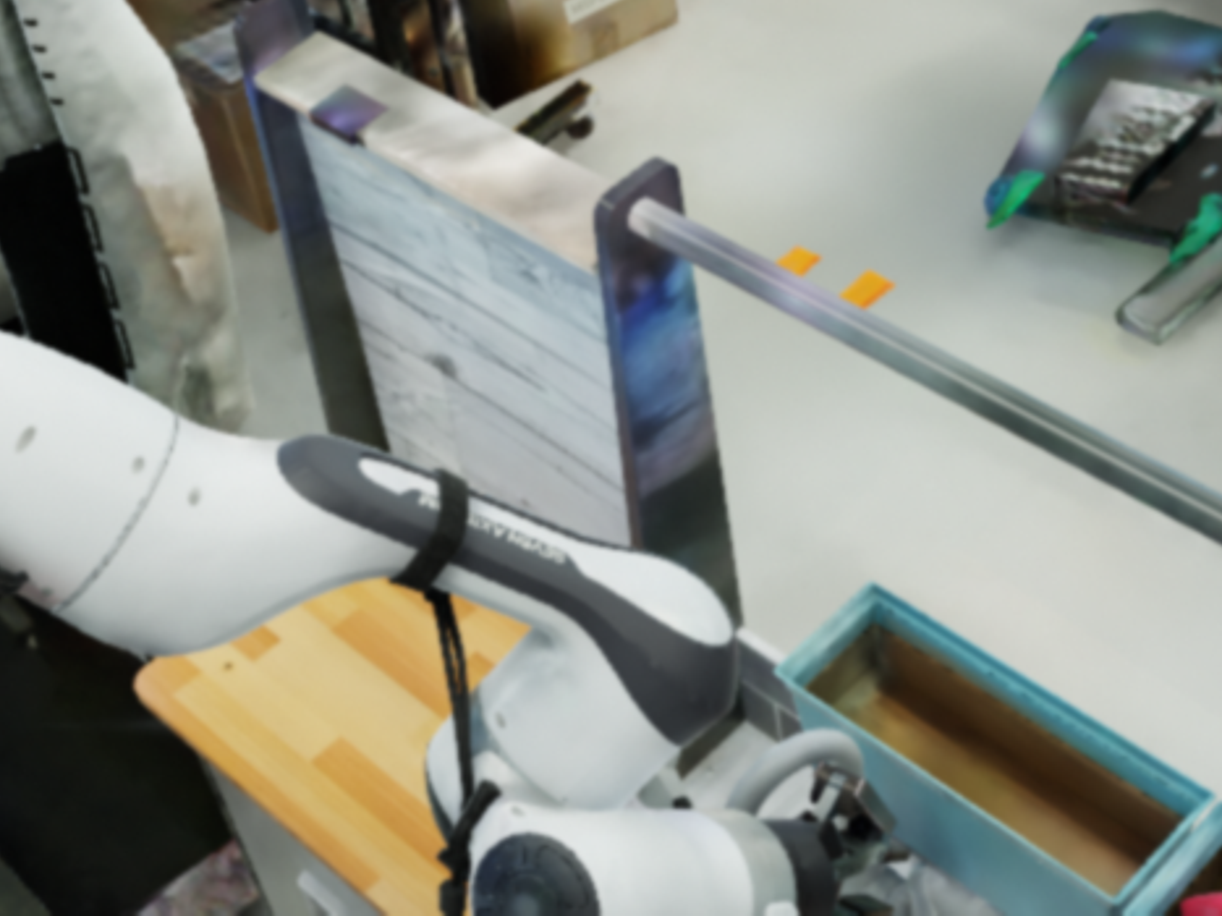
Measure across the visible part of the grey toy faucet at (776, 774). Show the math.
Actual size ≈ 8.2 cm
Endpoints: (733, 789), (857, 747)
Apparent size = √((857 - 733)² + (789 - 747)²) = 131 px
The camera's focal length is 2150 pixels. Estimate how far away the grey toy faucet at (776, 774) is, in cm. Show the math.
Depth = focal length × actual size / apparent size = 2150 × 8.2 / 131 = 134.6 cm
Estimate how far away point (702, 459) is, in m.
1.359
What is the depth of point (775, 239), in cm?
281.1
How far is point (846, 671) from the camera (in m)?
1.412
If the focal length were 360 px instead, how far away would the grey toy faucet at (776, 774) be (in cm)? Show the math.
Depth = focal length × actual size / apparent size = 360 × 8.2 / 131 = 22.5 cm
